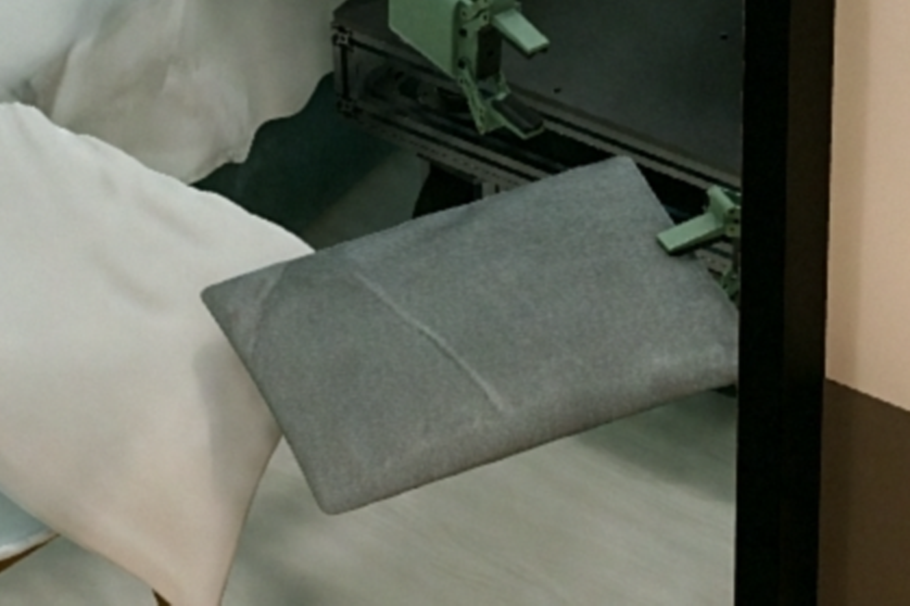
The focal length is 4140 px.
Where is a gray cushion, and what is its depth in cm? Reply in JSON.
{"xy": [472, 385], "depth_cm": 332.2}
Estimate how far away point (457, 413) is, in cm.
330.5
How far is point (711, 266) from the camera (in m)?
4.062
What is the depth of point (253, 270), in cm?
355.7
